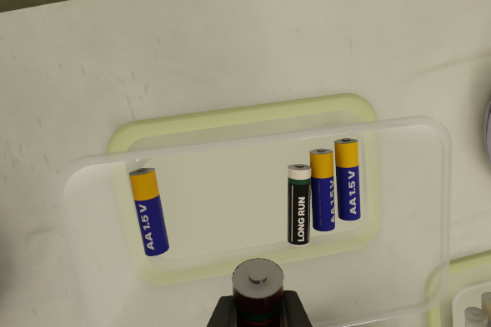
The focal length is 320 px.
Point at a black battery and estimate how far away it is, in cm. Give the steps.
Location: (298, 200)
Opposite edges: (299, 164), (299, 247)
Size in the image = 247 - 164 = 83 px
Actual size: about 5.1 cm
Distance = focal length * actual size / size in the image = 320 * 5.1 / 83 = 19.7 cm
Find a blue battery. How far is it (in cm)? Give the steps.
Location: (150, 230)
Opposite edges: (141, 168), (158, 254)
Size in the image = sqrt((158 - 141)^2 + (254 - 168)^2) = 88 px
Actual size: about 5.1 cm
Distance = focal length * actual size / size in the image = 320 * 5.1 / 88 = 18.5 cm
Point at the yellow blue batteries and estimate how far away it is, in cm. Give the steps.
Location: (321, 195)
Opposite edges: (321, 148), (323, 231)
Size in the image = sqrt((323 - 321)^2 + (231 - 148)^2) = 83 px
Actual size: about 5.1 cm
Distance = focal length * actual size / size in the image = 320 * 5.1 / 83 = 19.7 cm
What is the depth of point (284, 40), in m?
0.189
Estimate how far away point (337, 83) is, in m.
0.199
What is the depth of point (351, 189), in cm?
19.4
